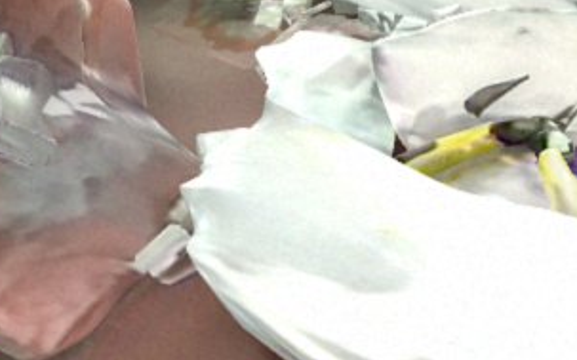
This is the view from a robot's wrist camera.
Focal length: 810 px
### Estimate, in the real 3D scene, the distance from pixel x=139, y=126 to the pink sheet near x=69, y=248.
7.1 centimeters

### Which one's further back, pixel x=244, y=248 or the pink sheet near x=69, y=248?
the pink sheet near x=69, y=248

### Let me know the depth of pixel x=530, y=138.
36.8 centimeters

### What is the distance between the camera and pixel x=429, y=42?
40.9 centimeters

